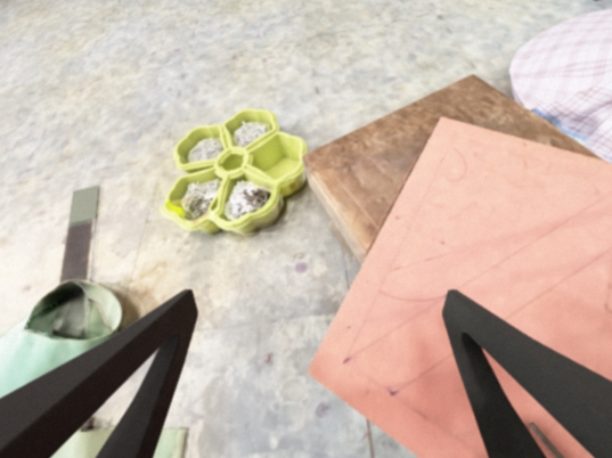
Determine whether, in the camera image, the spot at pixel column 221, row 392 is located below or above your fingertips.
below
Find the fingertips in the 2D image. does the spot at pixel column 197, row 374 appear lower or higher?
lower
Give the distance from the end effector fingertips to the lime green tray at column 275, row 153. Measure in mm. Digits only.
379
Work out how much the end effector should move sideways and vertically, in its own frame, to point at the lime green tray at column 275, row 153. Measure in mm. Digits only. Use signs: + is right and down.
[-73, 55]
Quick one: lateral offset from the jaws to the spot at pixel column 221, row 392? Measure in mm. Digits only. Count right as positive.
-113
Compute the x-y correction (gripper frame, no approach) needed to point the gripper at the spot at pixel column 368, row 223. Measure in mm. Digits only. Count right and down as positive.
[48, 55]
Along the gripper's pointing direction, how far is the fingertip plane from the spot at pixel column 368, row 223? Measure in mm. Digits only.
145
